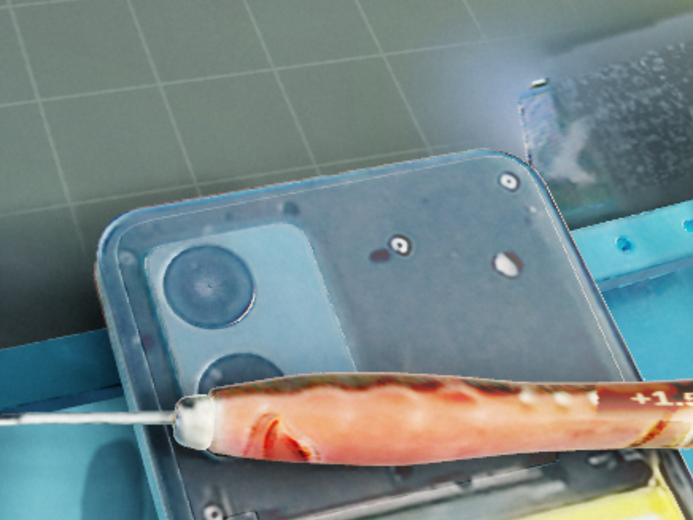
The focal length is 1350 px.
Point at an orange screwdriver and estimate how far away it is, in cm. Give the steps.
Location: (681, 419)
Opposite edges: (361, 372), (361, 465)
Size in pixels = 465 - 372 = 93 px
Real size ≈ 1.3 cm
Depth = focal length · real size / size in pixels = 1350 · 1.3 / 93 = 18.9 cm
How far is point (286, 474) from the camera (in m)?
0.19
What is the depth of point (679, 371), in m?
0.24
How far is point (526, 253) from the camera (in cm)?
21.3
